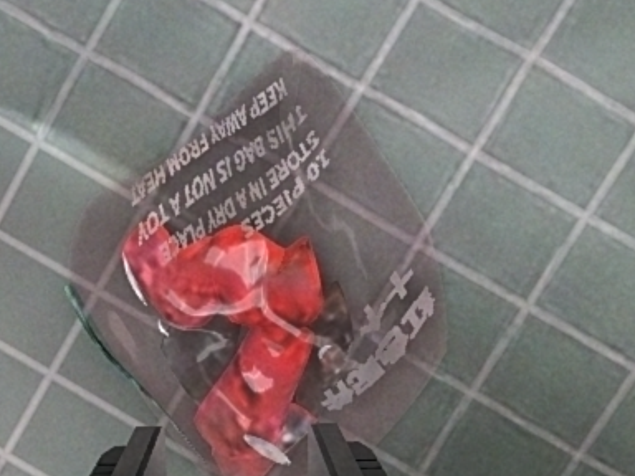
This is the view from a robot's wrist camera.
Comparing the point at (488, 385) and the point at (184, 237), the more distant object is the point at (488, 385).
A straight line from the point at (500, 66) to the clear bag at (298, 218) would be 4 inches long.
Given the clear bag at (298, 218) and the point at (617, 118), the farther one from the lens is the point at (617, 118).
From the viewpoint of this photo, the point at (138, 63) is 9 inches away.
Seen from the camera, the point at (500, 379) lies at a depth of 9 inches.
